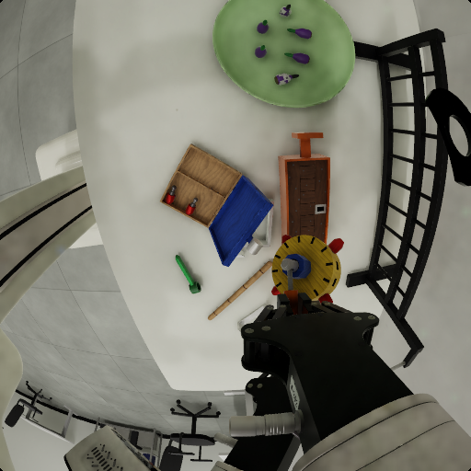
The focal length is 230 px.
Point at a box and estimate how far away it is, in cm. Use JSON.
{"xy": [219, 183], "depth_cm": 32.2}
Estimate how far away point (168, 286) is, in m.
0.407
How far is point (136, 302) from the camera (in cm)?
42.5
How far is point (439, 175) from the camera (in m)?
0.186
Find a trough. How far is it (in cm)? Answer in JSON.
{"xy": [303, 202], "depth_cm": 30.5}
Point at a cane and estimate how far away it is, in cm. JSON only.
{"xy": [224, 304], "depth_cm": 41.9}
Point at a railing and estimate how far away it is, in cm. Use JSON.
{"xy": [399, 61], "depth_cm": 22.1}
